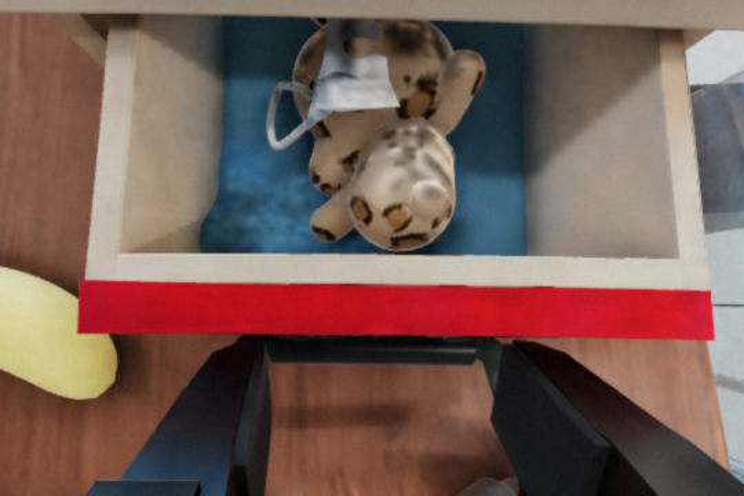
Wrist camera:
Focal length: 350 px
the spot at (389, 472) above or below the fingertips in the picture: below
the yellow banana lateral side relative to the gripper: left
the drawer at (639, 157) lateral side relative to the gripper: right
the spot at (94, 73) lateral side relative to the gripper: left
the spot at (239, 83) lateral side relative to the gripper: left
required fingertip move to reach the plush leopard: right by 0.3 inches; up by 2.5 inches; forward by 0.9 inches
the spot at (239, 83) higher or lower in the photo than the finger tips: higher
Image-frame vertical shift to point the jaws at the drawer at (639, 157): up
